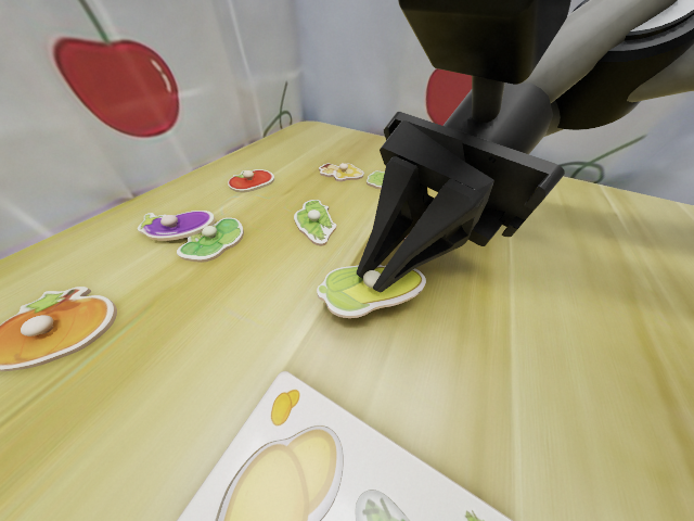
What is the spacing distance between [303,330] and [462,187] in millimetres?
138

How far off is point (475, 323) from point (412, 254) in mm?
92

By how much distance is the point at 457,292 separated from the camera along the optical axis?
7.55 inches

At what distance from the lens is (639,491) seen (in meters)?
0.114

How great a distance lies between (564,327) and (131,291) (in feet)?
1.151

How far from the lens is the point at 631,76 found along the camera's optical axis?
11.5cm

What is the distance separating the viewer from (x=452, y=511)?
101mm

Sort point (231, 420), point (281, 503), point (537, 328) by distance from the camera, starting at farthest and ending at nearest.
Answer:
point (537, 328) > point (231, 420) > point (281, 503)

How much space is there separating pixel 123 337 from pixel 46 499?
79mm

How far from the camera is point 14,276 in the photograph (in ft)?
0.593

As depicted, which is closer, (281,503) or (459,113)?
(281,503)

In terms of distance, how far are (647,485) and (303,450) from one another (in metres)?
0.184

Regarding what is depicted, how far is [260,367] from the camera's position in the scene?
14.4 cm

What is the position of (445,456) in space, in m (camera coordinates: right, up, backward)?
(0.054, -0.107, -0.119)

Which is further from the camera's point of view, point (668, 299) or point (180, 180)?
point (180, 180)

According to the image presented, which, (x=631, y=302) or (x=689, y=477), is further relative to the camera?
(x=631, y=302)

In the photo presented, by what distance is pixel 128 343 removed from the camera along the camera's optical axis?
15.0 centimetres

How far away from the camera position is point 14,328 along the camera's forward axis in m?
0.149

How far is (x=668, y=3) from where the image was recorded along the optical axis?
0.100 m

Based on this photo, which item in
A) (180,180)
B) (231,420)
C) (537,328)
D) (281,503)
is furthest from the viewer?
(180,180)

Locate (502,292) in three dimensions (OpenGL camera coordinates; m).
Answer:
(0.139, -0.029, -0.194)

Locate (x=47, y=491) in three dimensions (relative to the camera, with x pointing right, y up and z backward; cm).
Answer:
(-14.3, -11.0, -10.4)

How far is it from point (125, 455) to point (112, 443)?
11mm
